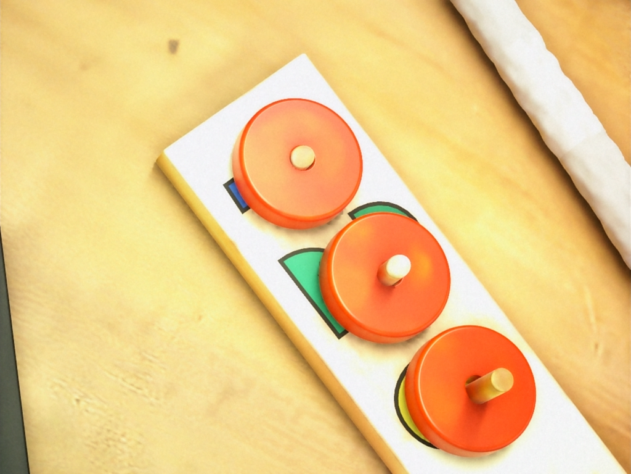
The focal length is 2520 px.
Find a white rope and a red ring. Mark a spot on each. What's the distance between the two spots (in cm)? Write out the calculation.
White rope: at (581, 137), depth ≈ 74.4 cm
Red ring: at (506, 418), depth ≈ 70.2 cm
Gap across the image ≈ 8.4 cm
Depth gap = 74.4 − 70.2 = 4.2 cm
Total distance = √(gap across the image² + depth gap²) = √(8.4² + 4.2²) = 9.4 cm
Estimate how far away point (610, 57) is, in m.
0.773
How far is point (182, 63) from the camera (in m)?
0.728
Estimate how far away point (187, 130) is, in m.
0.722
